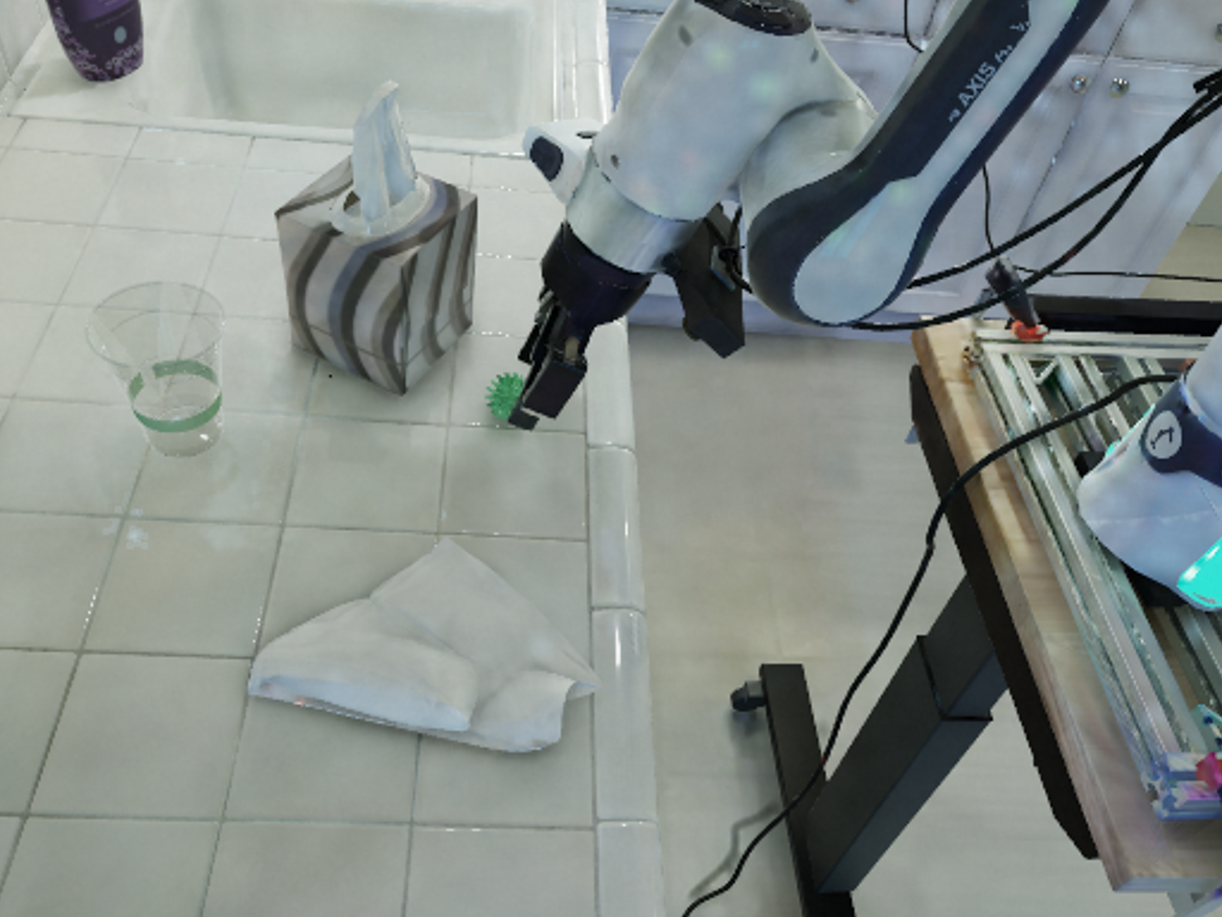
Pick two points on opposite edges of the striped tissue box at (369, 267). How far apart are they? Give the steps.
Actual size ≈ 17.4 cm
Edge pixels: (276, 230), (472, 308)
Size in pixels = √((472 − 276)² + (308 − 230)²) = 211 px
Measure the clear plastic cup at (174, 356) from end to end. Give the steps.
Actual size ≈ 12.1 cm
Edge pixels: (131, 286), (221, 432)
Size in pixels = √((221 − 131)² + (432 − 286)²) = 172 px
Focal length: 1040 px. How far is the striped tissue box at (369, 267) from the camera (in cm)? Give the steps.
Depth = focal length × actual size ÷ size in pixels = 1040 × 17.4 ÷ 211 = 85.8 cm
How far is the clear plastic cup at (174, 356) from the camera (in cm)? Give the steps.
Depth = focal length × actual size ÷ size in pixels = 1040 × 12.1 ÷ 172 = 73.2 cm
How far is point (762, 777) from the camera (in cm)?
167.4
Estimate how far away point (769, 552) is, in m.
1.972
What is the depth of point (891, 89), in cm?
190.0
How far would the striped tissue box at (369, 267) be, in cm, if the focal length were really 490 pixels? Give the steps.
Depth = focal length × actual size ÷ size in pixels = 490 × 17.4 ÷ 211 = 40.4 cm
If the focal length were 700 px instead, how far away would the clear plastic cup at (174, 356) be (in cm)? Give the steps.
Depth = focal length × actual size ÷ size in pixels = 700 × 12.1 ÷ 172 = 49.2 cm
